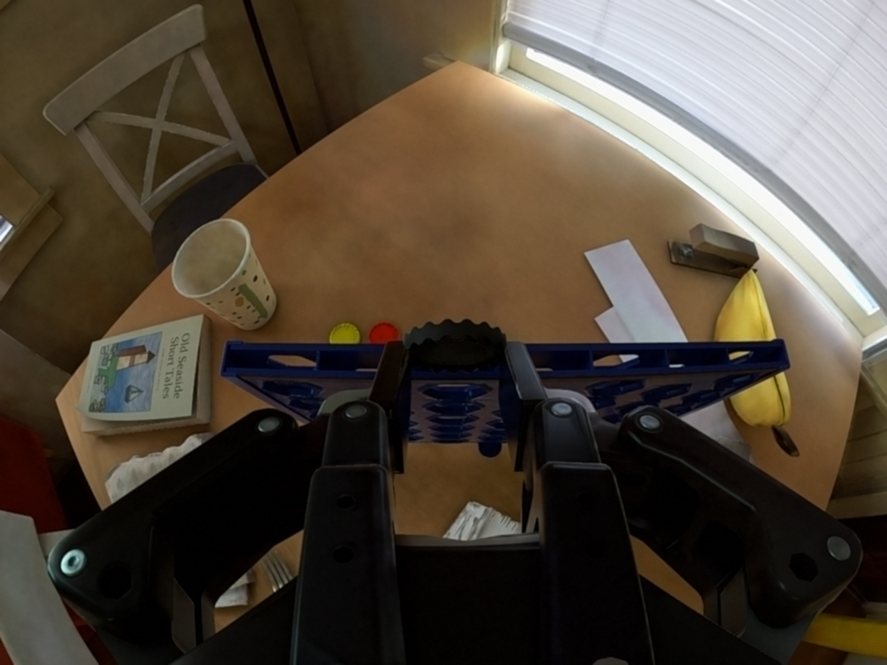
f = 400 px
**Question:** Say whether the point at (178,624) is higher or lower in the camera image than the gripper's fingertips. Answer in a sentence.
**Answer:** In the camera image, the point at (178,624) appears lower than the gripper's fingertips.

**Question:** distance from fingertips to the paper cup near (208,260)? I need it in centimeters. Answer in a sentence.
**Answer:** From the end effector fingertips to the paper cup near (208,260) it is 36.2 centimeters.

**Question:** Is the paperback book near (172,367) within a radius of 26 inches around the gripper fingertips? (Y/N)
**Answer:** Y

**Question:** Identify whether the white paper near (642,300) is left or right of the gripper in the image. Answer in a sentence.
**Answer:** To reach the white paper near (642,300), the hand has to go right.

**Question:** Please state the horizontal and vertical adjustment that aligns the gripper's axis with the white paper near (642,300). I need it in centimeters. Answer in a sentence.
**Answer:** The in-plane displacement from the gripper axis to the white paper near (642,300) amounts to 22.9 centimeters to the right and 6.5 centimeters down.

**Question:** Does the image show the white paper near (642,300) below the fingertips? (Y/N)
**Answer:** N.

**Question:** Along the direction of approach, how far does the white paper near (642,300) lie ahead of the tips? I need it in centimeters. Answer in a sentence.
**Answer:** Moving straight along its axis, the tool tip reaches the level of the white paper near (642,300) after 29.6 centimeters.

